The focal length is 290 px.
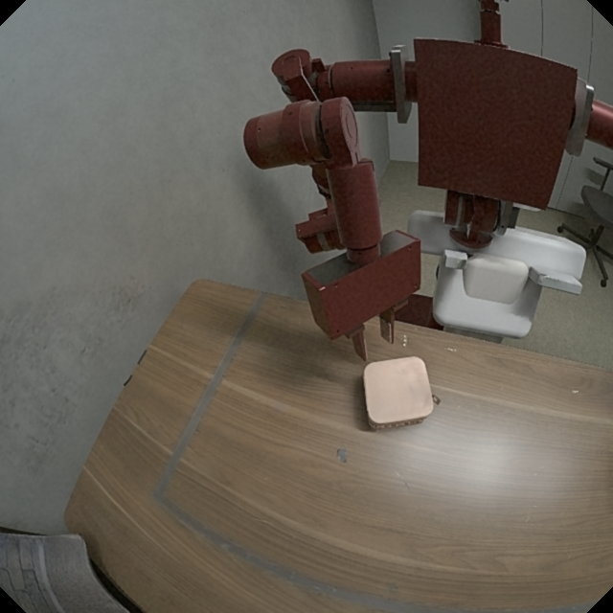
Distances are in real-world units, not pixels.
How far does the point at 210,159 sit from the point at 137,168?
0.225 meters

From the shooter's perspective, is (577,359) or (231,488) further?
(577,359)

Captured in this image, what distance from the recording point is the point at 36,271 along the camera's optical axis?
0.334m

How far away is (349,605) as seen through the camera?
244 mm

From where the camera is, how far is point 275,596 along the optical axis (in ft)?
0.880

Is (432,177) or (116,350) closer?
(432,177)

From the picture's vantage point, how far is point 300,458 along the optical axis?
1.332 feet

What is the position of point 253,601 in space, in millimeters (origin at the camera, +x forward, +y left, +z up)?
(263, 81, -451)

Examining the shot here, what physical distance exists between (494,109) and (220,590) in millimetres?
905

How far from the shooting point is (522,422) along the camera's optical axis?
1.146ft

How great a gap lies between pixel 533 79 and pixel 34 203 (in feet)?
2.756

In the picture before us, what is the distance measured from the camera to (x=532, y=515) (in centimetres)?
25.4

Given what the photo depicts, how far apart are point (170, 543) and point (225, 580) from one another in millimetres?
117

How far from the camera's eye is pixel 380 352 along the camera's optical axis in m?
0.489

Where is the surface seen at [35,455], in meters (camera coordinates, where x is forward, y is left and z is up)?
(0.335, 0.548, -0.302)

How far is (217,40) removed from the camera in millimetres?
505

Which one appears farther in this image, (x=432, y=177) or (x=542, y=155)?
(x=432, y=177)
